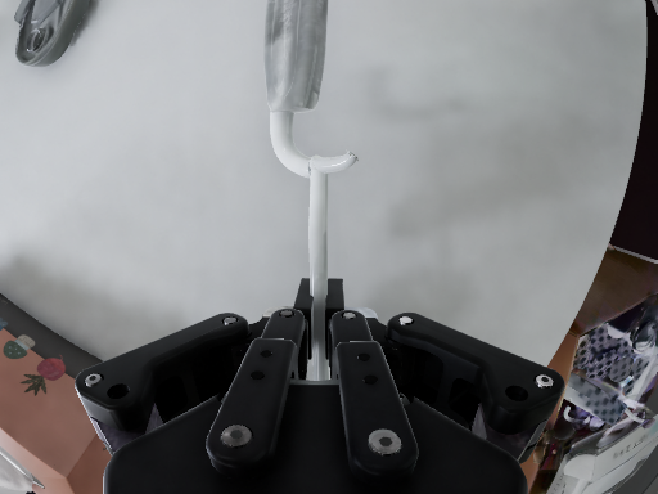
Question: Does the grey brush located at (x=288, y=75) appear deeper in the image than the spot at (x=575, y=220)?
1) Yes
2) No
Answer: 2) No

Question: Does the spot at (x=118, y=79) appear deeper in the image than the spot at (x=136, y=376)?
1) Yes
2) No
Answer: 1) Yes

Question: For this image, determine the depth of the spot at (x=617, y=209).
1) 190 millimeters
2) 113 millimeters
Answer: 1) 190 millimeters

